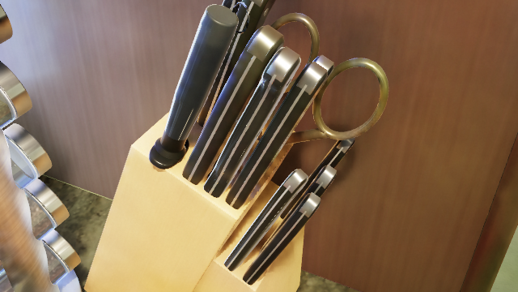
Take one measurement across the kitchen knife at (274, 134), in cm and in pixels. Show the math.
True span ≈ 1.3 cm
Endpoints: (266, 129), (284, 141)
Apparent span = √((284 - 266)² + (141 - 129)²) = 22 px
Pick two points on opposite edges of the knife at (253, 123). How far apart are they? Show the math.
True span ≈ 1.5 cm
Endpoints: (241, 116), (262, 128)
Apparent span = √((262 - 241)² + (128 - 116)²) = 24 px
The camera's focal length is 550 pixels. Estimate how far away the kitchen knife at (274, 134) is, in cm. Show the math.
Distance = focal length × true span / apparent span = 550 × 1.3 / 22 = 32.5 cm
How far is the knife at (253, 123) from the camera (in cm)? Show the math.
Distance = focal length × true span / apparent span = 550 × 1.5 / 24 = 34.4 cm
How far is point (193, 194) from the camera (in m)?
0.370
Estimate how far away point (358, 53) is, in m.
0.406
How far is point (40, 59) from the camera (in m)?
0.567
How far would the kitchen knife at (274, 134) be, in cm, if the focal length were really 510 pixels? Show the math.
Distance = focal length × true span / apparent span = 510 × 1.3 / 22 = 30.1 cm
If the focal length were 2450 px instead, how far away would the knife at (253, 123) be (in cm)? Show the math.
Distance = focal length × true span / apparent span = 2450 × 1.5 / 24 = 153.1 cm
